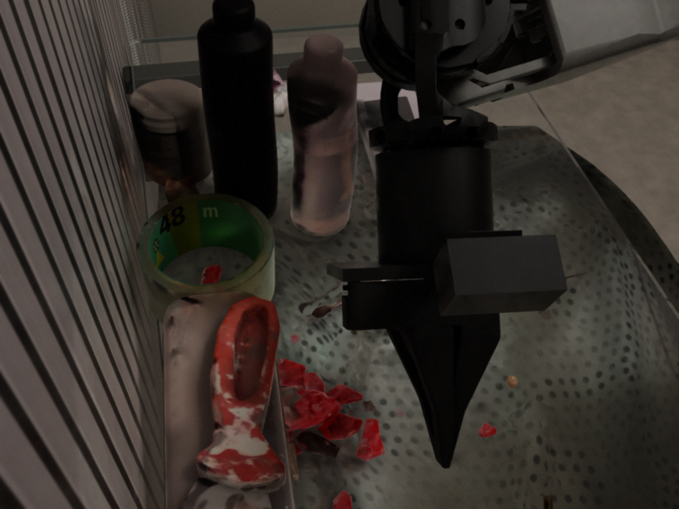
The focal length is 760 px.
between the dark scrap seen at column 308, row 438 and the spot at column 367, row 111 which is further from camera the spot at column 367, row 111
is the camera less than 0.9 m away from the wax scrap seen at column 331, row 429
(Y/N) Y
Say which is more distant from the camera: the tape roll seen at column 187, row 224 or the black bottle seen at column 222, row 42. the tape roll
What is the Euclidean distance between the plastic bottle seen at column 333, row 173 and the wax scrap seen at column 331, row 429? 0.174 m
